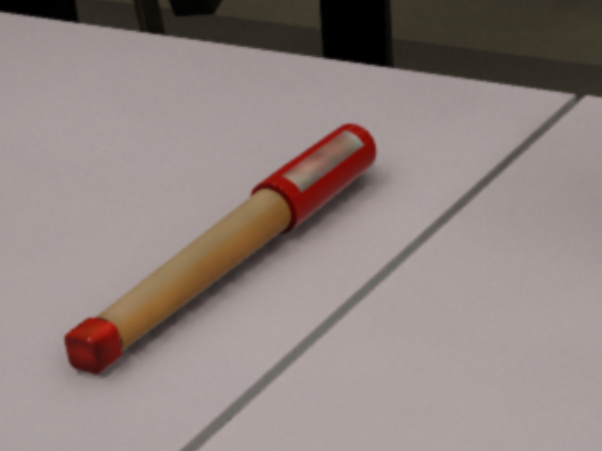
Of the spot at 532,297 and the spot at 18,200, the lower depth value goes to the spot at 532,297.
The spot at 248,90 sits 54.4 cm from the camera.
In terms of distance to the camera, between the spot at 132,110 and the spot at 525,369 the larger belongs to the spot at 132,110.
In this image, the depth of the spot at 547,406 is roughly 35.2 cm.
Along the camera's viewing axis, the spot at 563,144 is 48.3 cm out.
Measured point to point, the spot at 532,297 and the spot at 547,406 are 5.2 cm apart.
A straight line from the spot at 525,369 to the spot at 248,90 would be 20.8 cm long.
